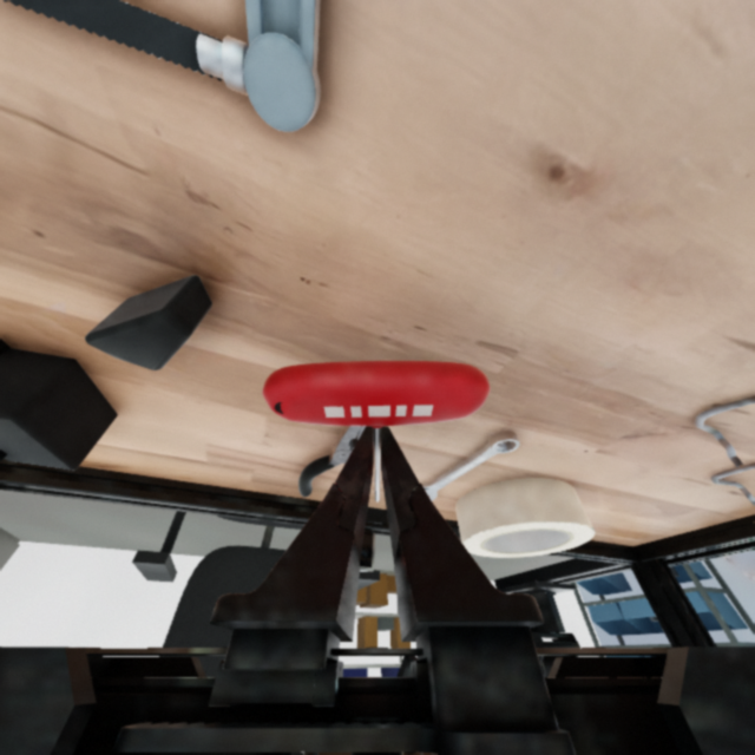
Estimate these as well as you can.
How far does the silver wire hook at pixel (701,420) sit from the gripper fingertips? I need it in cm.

22.1

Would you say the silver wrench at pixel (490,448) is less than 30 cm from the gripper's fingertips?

yep

